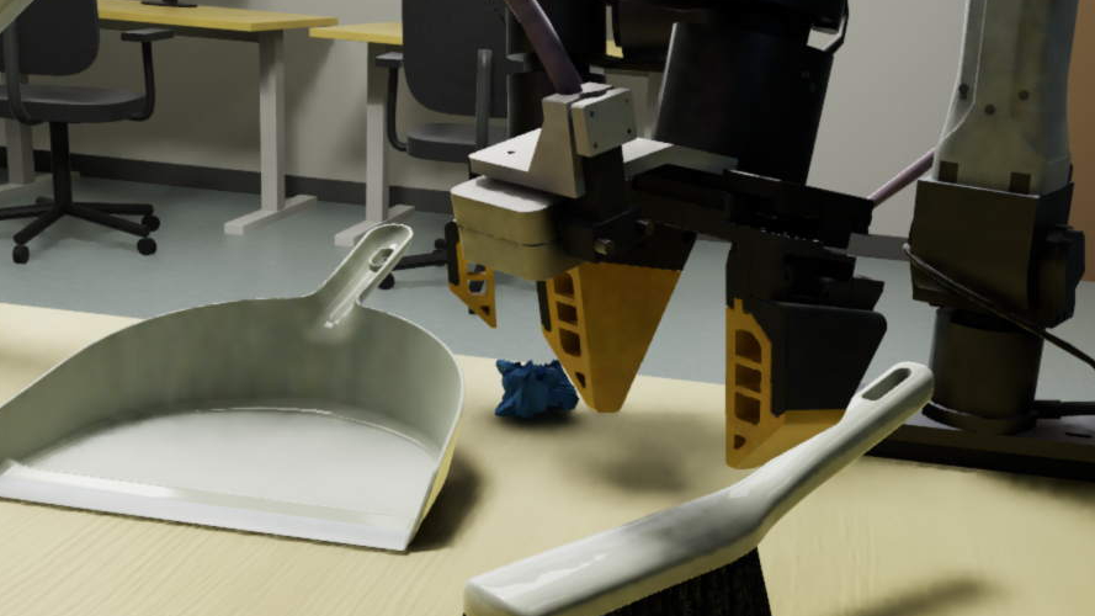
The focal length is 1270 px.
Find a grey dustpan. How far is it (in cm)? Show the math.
Position in the image: (228, 446)
Endpoints: (84, 346), (464, 396)
Size in the image = √((464 − 84)² + (396 − 346)²) = 383 px
Real size ≈ 20.1 cm
Depth = focal length × real size ÷ size in the image = 1270 × 20.1 ÷ 383 = 66.7 cm
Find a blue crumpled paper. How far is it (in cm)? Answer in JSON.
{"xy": [543, 389], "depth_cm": 73.9}
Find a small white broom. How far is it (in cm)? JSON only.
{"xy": [584, 603], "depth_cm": 42.3}
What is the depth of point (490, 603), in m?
0.412
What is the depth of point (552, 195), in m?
0.383
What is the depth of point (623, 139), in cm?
36.6
